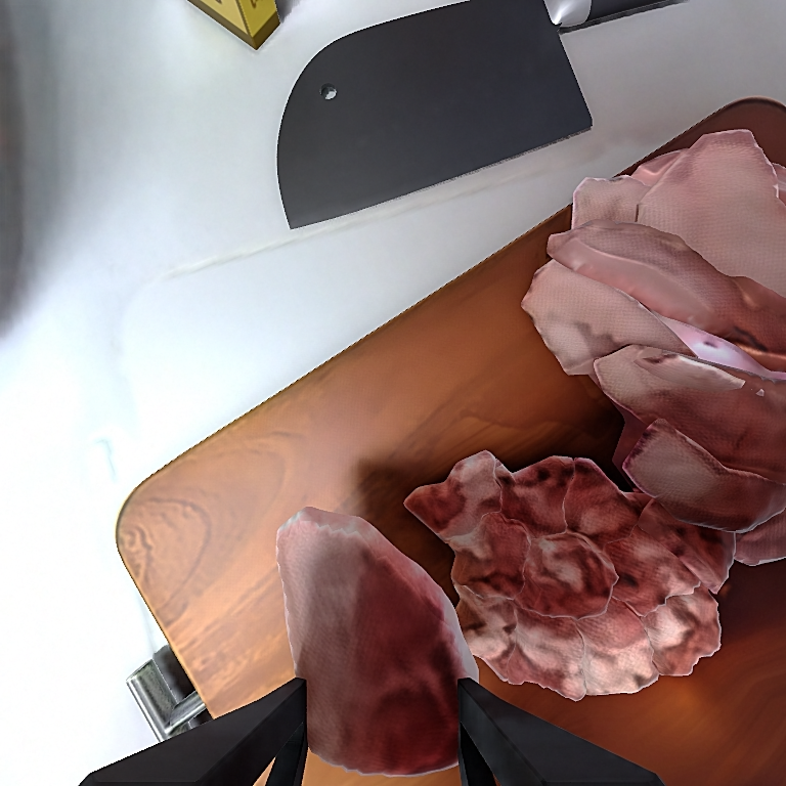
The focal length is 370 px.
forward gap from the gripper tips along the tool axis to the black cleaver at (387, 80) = 6.5 centimeters.
